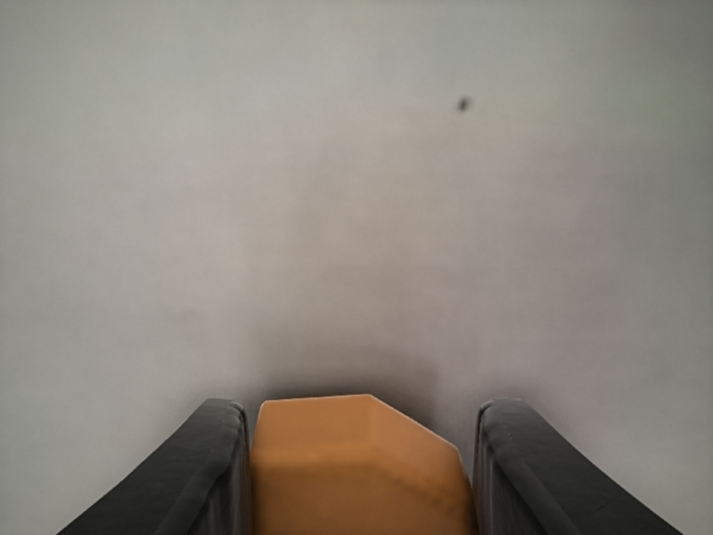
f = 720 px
I'd like the distance from the camera to pixel (x=14, y=432).
A. 31 centimeters
B. 10 centimeters
C. 5 centimeters
D. 17 centimeters
B
Between pixel (x=460, y=12) and pixel (x=589, y=441), what's closest to the camera?
A. pixel (x=589, y=441)
B. pixel (x=460, y=12)
B
What distance separates pixel (x=294, y=117) from the camera?
A. 4 centimeters
B. 8 centimeters
B
If I'm looking through this camera, how far away is pixel (x=46, y=296)?
A. 9 centimeters
B. 17 centimeters
C. 33 centimeters
A
Looking at this photo, what's the depth of pixel (x=20, y=30)?
A. 2 centimeters
B. 8 centimeters
C. 15 centimeters
D. 4 centimeters
B
Less than 20 centimeters from the camera: is that where pixel (x=214, y=18) is?
A. No
B. Yes
B
Kindly provide the distance between pixel (x=14, y=432) and pixel (x=460, y=12).
A. 4 centimeters
B. 16 centimeters
C. 8 centimeters
C
